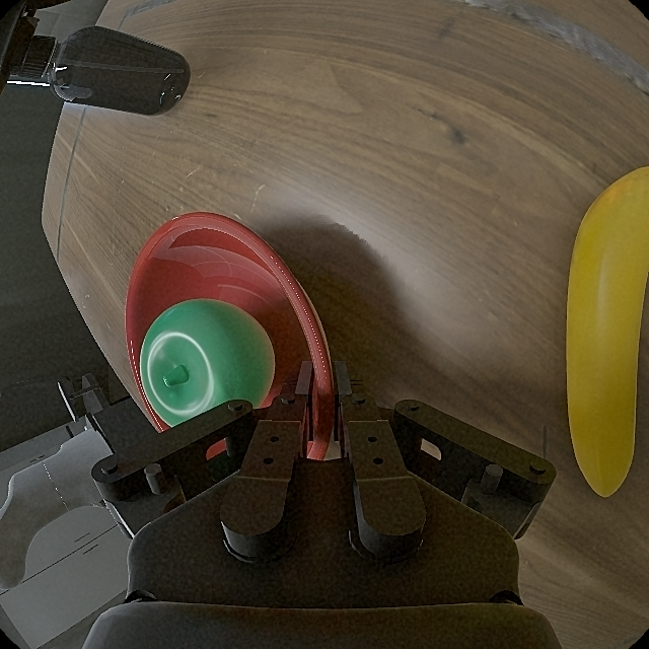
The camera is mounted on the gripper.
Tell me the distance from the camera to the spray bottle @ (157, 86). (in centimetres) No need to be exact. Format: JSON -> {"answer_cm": 16}
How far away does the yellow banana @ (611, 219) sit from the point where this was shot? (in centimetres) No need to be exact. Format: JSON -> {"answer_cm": 7}
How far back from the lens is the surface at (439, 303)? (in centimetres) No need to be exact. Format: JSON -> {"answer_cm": 14}
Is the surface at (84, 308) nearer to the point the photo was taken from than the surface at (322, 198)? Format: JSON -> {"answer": false}
